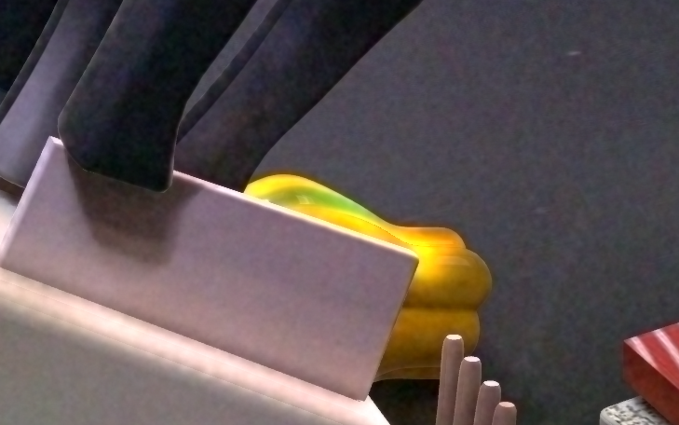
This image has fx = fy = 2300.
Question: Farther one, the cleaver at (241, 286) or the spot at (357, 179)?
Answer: the spot at (357, 179)

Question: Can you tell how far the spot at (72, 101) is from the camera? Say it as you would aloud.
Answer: twenty-seven centimetres

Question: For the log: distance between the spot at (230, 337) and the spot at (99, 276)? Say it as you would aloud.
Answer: two centimetres

